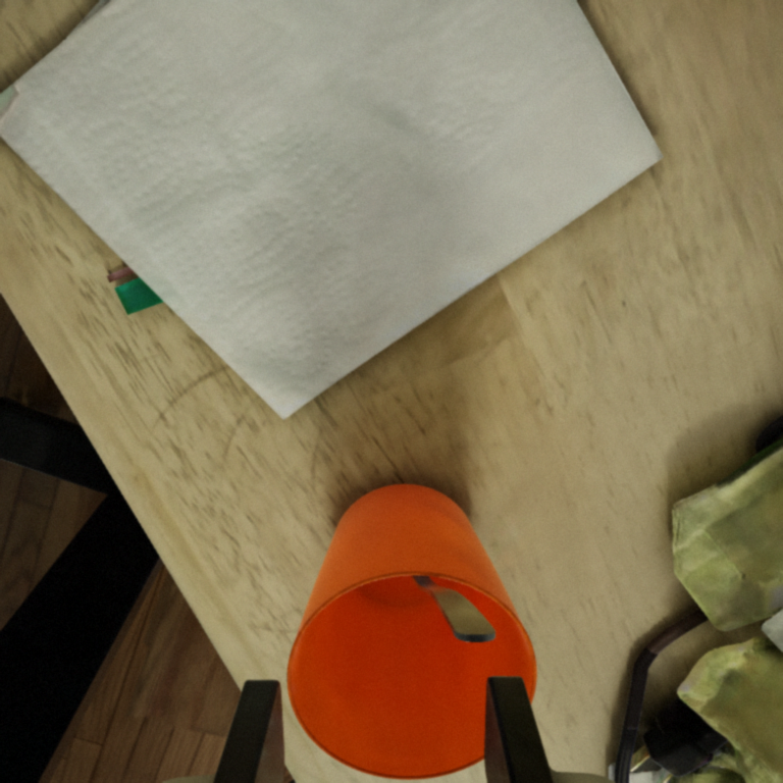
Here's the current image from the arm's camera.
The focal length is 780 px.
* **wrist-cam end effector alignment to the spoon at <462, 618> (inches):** 0.7 to the right, then 0.6 up
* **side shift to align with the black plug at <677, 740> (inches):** 4.8 to the right
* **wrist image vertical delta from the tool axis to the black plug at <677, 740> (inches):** 4.3 down
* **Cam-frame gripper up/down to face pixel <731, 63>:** up
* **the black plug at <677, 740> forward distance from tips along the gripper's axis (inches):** 6.0
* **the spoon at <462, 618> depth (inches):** 6.7
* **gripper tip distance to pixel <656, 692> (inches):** 9.0
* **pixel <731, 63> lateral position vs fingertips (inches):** 4.6 to the right
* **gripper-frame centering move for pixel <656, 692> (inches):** 4.6 to the right, then 3.8 down
